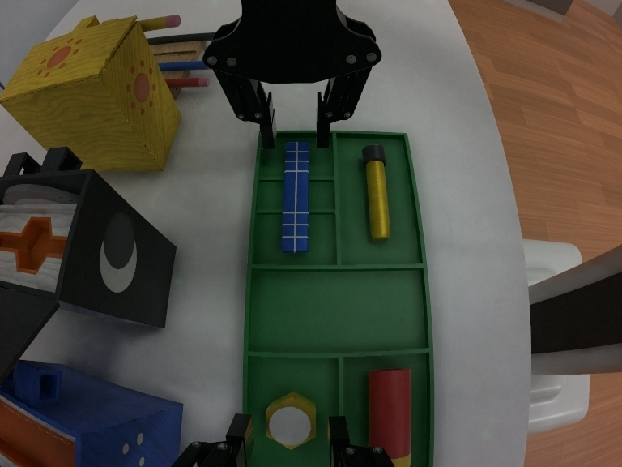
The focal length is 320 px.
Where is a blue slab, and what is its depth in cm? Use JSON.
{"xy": [297, 150], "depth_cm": 21.5}
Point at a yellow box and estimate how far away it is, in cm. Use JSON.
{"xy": [111, 107], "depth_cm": 15.3}
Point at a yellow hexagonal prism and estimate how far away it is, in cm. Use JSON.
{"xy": [289, 424], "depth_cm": 13.2}
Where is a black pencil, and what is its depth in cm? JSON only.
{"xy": [168, 40], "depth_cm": 26.4}
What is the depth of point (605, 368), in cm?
27.7
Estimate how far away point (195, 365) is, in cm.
17.4
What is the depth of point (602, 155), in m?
1.164
